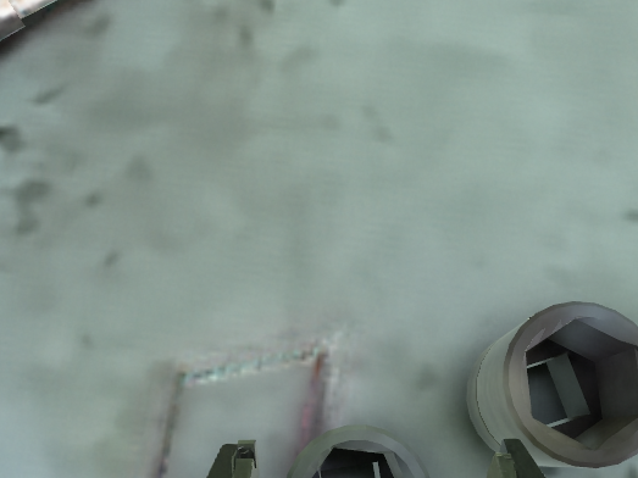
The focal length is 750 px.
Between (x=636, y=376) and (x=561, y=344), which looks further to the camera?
(x=561, y=344)

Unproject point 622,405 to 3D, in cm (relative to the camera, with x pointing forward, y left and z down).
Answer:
(13.8, -5.6, 3.1)

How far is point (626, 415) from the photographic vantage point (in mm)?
137

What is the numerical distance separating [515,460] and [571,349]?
0.154ft

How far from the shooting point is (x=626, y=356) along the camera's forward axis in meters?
0.136

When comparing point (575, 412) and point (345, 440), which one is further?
point (575, 412)

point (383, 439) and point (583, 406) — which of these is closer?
point (383, 439)

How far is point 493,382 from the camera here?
13.8cm

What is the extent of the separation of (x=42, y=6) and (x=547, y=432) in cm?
15.3

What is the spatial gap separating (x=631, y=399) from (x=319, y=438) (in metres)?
0.057

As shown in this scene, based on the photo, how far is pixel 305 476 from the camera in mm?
126

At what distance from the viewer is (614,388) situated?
142 mm

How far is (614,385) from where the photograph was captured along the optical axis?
0.142m

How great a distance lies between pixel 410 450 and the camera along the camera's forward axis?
0.415ft

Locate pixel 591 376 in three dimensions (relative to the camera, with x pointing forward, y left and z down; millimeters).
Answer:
(151, -55, 28)

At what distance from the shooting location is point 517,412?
0.419 feet
